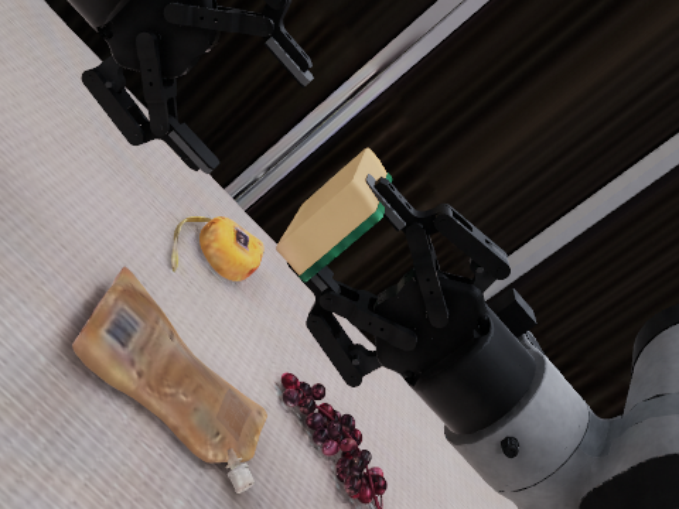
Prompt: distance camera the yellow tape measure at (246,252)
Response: 32.9 in.

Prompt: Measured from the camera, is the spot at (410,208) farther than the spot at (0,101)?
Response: Nope.

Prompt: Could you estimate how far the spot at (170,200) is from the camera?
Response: 33.4 in.

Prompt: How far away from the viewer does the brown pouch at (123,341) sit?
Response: 22.6 in.

